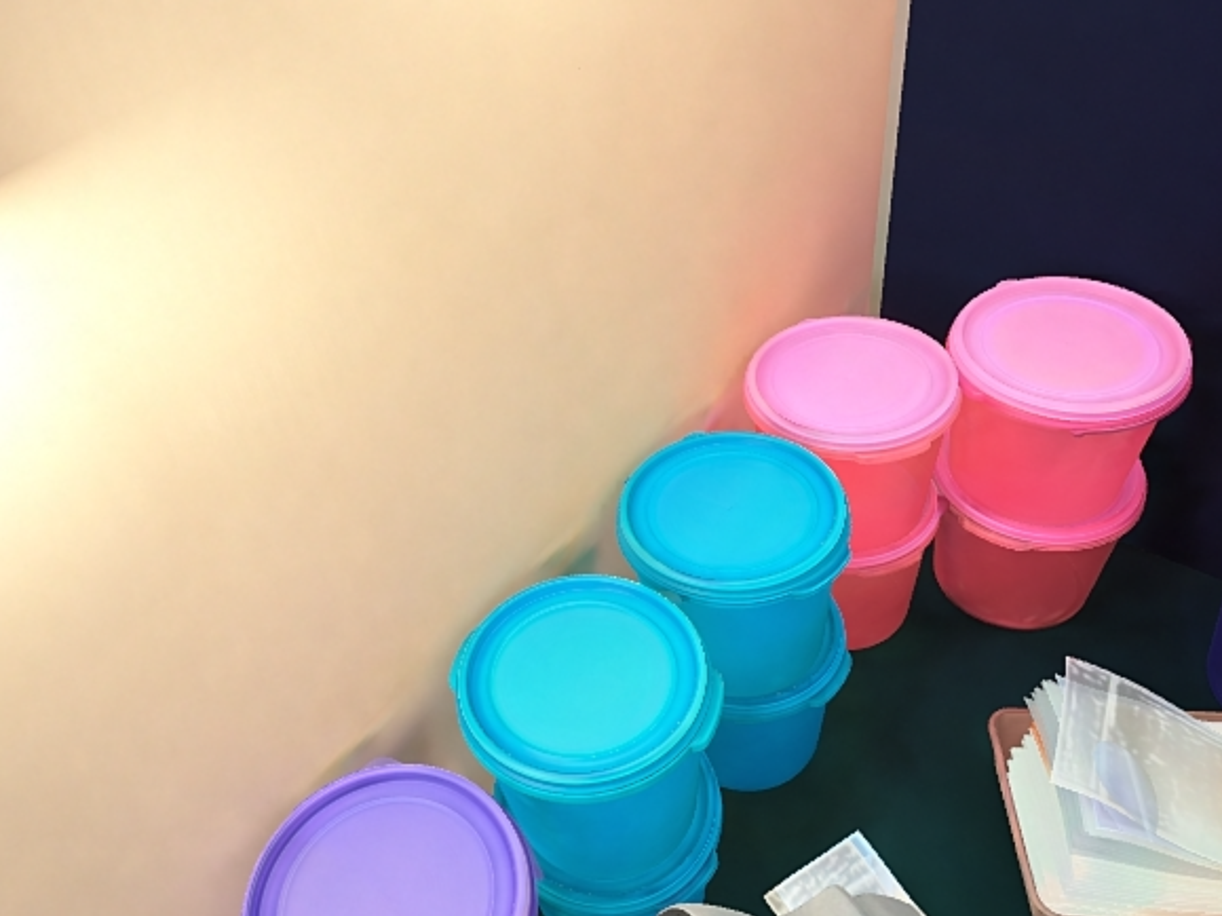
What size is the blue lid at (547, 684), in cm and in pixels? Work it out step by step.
Physical size ≈ 20.6 cm
Edges: (455, 684), (711, 684)
Apparent size = 711 − 455 = 256 px
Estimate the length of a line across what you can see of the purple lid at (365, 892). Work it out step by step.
Physical size ≈ 20.8 cm
Edges: (244, 892), (533, 892)
Apparent size = 533 − 244 = 289 px
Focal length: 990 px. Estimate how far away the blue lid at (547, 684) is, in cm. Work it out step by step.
Distance from the camera = focal length × physical size / apparent size = 990 × 20.6 / 256 = 79.7 cm
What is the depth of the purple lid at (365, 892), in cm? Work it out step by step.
Distance from the camera = focal length × physical size / apparent size = 990 × 20.8 / 289 = 71.3 cm
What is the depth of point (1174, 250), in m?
1.001
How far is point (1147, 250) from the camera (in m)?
1.019
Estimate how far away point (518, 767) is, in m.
0.753
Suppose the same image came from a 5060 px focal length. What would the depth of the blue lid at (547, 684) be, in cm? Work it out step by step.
Distance from the camera = focal length × physical size / apparent size = 5060 × 20.6 / 256 = 407.2 cm
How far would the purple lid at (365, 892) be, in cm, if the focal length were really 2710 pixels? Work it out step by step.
Distance from the camera = focal length × physical size / apparent size = 2710 × 20.8 / 289 = 195.0 cm
